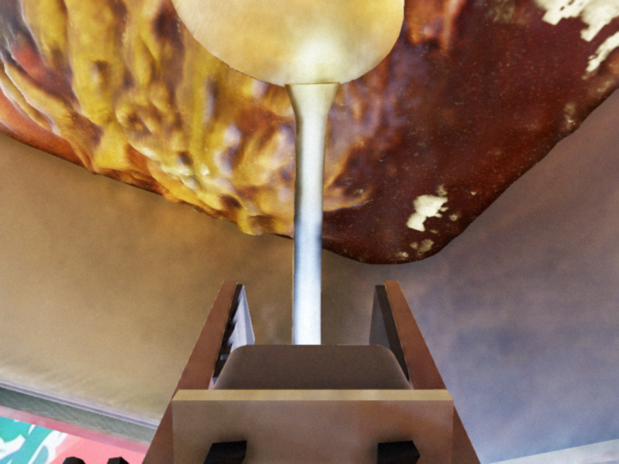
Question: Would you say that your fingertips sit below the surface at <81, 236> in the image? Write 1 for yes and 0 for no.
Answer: 1.

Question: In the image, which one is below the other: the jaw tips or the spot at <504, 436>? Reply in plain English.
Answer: The spot at <504, 436> appears below the jaw tips in the image.

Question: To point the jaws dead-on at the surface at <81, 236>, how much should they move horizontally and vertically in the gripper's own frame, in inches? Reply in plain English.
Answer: The in-plane displacement from the gripper axis to the surface at <81, 236> amounts to 4.7 in to the left and 0.6 in down.

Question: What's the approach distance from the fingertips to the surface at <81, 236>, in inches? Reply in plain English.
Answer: To be level with the surface at <81, 236>, the gripper must still advance 3.0 in.

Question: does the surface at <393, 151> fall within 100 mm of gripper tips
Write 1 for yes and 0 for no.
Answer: 1

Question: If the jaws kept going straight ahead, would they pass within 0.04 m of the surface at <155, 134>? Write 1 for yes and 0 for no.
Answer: 0

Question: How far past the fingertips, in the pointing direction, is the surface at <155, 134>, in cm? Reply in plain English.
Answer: Only counting the approach direction, the surface at <155, 134> is forward of the fingertip plane by 6.3 cm.

